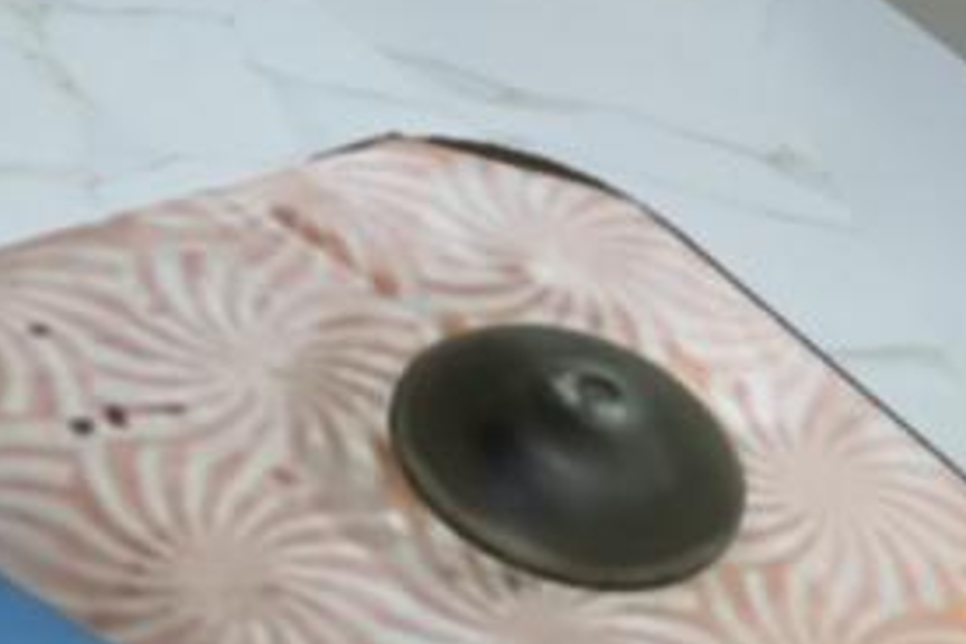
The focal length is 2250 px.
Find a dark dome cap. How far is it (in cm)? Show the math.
Position in the image: (631, 439)
Edges: (402, 373), (733, 538)
Span in the image = √((733 − 402)² + (538 − 373)²) = 370 px
Actual span ≈ 3.0 cm
Depth = focal length × actual span / span in the image = 2250 × 3.0 / 370 = 18.2 cm
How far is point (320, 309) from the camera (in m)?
0.19
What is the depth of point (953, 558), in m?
0.19
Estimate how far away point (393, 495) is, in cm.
17.4
